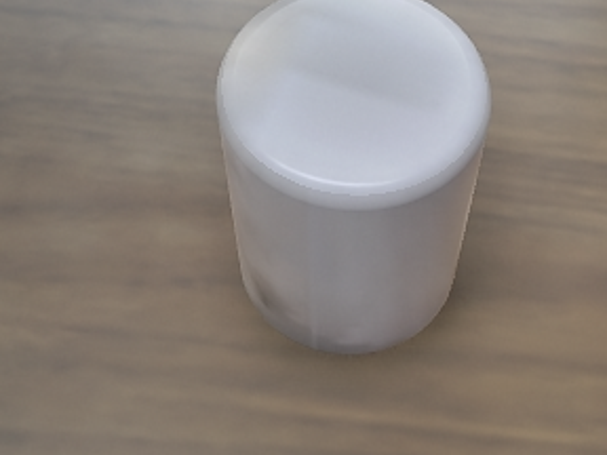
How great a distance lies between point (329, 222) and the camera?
4.55 inches

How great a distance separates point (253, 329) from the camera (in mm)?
152

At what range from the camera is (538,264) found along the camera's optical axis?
0.16 metres

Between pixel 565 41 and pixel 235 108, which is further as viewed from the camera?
pixel 565 41

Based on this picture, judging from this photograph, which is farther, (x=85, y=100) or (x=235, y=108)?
(x=85, y=100)

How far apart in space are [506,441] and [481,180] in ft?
0.15

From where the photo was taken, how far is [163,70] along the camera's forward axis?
17.7cm

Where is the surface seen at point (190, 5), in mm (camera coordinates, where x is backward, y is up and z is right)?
(-184, 40, -20)

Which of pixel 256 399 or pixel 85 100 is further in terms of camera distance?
pixel 85 100

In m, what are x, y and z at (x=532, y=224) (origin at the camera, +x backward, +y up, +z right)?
(-0.160, 0.001, 0.037)

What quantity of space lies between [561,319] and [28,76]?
0.10 m

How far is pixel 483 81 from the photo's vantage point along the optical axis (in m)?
0.12

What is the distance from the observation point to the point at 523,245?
6.22 inches

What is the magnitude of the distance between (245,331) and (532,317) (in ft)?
0.14

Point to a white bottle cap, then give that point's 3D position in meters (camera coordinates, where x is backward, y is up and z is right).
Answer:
(365, 100), at (-0.117, 0.015, 0.007)

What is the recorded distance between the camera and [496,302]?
0.15 meters

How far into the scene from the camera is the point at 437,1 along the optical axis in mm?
184

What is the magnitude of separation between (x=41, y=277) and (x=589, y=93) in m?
0.10
